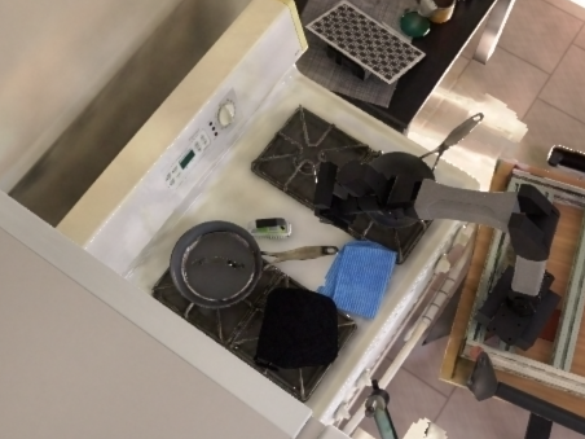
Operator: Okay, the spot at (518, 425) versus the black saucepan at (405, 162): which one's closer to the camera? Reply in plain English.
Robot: The black saucepan at (405, 162), it seems.
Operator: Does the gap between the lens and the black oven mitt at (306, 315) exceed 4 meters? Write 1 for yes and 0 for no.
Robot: 0
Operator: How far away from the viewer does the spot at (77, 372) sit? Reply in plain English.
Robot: Roughly 0.84 meters.
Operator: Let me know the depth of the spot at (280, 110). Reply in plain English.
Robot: Roughly 1.89 meters from the viewpoint.
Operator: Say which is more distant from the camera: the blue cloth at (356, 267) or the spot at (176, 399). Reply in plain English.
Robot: the blue cloth at (356, 267)
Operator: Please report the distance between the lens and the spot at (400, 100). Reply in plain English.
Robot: I'd say 2.08 meters.
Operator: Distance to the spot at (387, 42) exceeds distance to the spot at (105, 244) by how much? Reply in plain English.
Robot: It's 0.64 meters farther away.
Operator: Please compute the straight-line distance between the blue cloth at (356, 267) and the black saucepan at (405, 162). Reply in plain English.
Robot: Best guess: 0.27 meters.
